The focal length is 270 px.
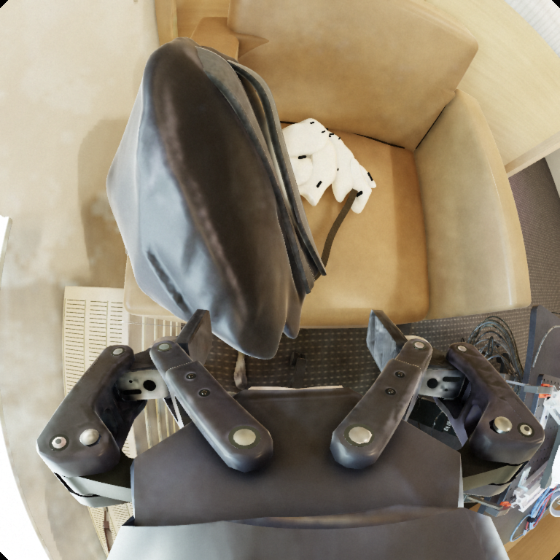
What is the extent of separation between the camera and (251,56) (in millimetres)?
434

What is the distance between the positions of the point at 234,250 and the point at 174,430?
1.917ft

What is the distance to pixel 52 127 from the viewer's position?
23.2 centimetres

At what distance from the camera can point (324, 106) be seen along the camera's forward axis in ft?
1.83

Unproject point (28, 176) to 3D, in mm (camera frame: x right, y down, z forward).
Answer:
(-312, -128, 210)

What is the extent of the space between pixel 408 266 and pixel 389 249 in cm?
7.6

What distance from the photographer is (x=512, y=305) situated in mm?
408

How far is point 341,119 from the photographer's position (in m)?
0.60

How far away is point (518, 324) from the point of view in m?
1.21

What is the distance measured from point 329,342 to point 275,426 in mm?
938

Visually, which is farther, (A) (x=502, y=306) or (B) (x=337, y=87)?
(B) (x=337, y=87)

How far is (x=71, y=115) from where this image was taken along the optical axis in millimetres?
267

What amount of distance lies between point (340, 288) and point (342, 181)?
0.824 ft

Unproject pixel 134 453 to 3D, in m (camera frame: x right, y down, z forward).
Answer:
(-0.220, 0.263, 0.306)

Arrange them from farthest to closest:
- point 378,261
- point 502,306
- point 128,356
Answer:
1. point 378,261
2. point 502,306
3. point 128,356

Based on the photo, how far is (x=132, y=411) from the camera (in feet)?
0.28

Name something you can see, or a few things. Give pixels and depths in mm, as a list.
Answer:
- black backpack [184, 240]: 196 mm

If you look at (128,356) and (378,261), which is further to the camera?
(378,261)
